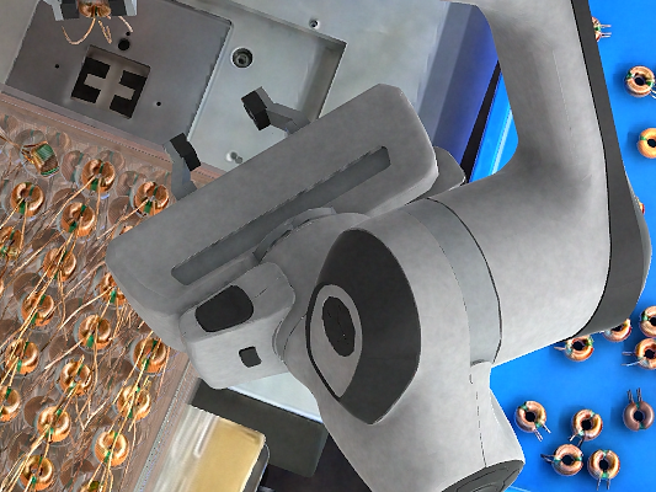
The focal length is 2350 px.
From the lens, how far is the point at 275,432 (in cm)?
203.2

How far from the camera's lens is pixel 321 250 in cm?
130.0

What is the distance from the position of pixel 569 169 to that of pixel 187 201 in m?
0.251

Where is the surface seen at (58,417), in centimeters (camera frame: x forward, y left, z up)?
(143.5, 16.5, -10.5)

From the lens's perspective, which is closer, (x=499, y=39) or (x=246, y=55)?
(x=499, y=39)

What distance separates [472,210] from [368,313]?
0.258ft

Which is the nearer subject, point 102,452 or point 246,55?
point 102,452

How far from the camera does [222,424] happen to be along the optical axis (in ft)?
5.285

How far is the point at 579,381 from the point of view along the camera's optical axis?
1658 mm

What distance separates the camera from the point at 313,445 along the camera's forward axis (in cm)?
202.8

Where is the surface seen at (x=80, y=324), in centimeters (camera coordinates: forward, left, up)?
(145.0, 15.3, -4.8)

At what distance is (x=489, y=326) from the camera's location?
1.198 metres

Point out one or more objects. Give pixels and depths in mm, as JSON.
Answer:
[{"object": "untrimmed coil", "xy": [32, 362], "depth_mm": 1436}, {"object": "brown coil", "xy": [638, 426], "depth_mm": 1641}]

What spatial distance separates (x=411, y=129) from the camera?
1.359 metres

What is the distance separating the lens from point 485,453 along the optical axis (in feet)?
4.040

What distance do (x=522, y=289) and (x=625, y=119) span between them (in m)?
0.519

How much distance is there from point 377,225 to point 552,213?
0.092 meters

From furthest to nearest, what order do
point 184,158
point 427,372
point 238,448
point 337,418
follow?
point 238,448
point 184,158
point 337,418
point 427,372
